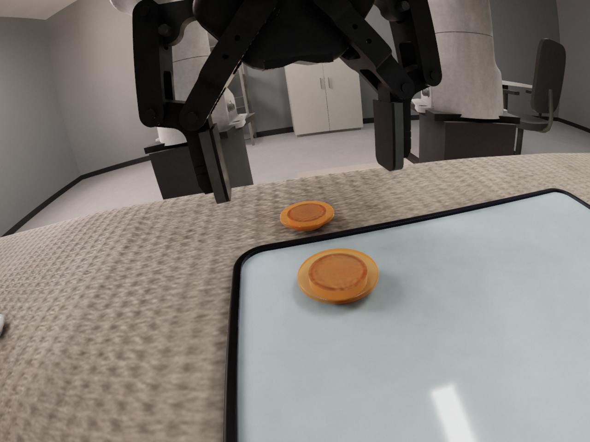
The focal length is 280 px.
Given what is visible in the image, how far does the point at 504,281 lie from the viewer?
0.292ft

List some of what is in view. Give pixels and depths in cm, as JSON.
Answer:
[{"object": "small orange disc", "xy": [317, 213], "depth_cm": 15.1}]

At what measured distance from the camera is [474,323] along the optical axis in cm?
7.7

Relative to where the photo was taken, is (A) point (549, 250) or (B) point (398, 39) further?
(B) point (398, 39)

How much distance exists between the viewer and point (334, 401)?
65 millimetres

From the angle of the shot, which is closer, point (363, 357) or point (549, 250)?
point (363, 357)

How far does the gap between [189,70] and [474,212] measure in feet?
1.478

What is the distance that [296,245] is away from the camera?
5.24 inches

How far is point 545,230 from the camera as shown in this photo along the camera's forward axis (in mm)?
109

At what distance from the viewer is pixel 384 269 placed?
0.110m

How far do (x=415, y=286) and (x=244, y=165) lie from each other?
20.00 inches

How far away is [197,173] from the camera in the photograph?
12.9cm

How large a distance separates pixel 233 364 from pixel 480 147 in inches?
18.62

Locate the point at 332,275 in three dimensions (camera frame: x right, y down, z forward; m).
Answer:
(0.013, 0.019, 0.099)

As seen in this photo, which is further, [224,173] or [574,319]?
[224,173]

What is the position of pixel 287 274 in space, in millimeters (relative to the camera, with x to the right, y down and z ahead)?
(-3, 22, 116)

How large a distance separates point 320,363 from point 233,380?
0.026 meters

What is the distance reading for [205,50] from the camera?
0.410 m
